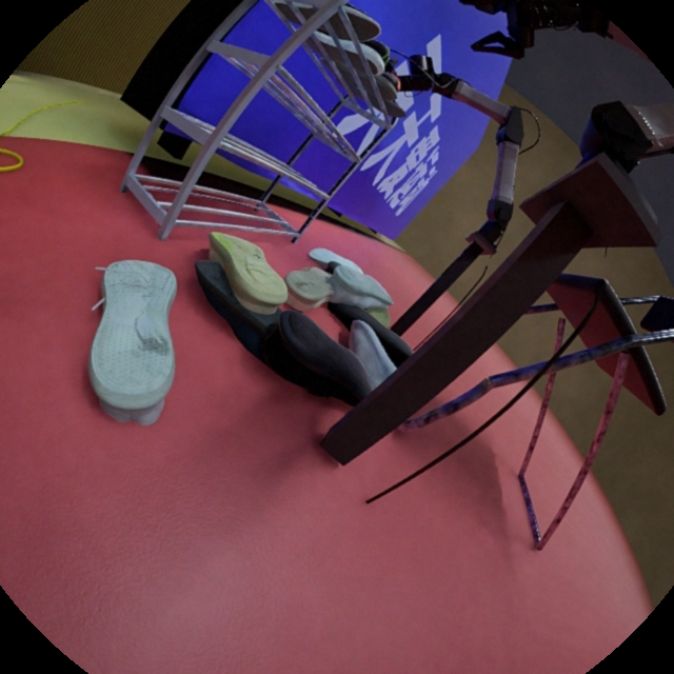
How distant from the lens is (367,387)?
44.7 centimetres

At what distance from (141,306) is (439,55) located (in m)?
1.784

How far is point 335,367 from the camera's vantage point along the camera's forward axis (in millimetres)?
390

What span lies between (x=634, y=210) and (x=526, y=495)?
914 millimetres

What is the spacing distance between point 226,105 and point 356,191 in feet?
4.509

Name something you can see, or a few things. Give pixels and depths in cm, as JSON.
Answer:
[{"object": "grey metal shoe rack", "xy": [202, 135], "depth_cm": 36.4}, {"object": "black shoe", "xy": [305, 363], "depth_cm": 36.4}, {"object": "dark grey shoe", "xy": [225, 300], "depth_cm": 37.1}, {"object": "white shoe", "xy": [142, 354], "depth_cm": 22.0}]

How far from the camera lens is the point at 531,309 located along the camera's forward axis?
67.7cm

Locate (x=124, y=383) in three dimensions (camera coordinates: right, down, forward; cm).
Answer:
(-17.6, 3.9, 19.3)

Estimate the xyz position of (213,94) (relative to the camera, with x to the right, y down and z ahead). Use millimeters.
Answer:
(-310, -609, 494)

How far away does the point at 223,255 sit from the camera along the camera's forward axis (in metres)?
0.415

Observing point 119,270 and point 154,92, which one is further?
point 154,92

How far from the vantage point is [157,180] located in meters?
0.516

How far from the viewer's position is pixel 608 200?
5.27 inches

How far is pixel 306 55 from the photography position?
575 mm

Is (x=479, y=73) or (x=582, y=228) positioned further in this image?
(x=479, y=73)

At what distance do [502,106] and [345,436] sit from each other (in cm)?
96.8

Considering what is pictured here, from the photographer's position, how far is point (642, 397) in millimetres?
375

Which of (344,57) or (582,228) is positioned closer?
(582,228)
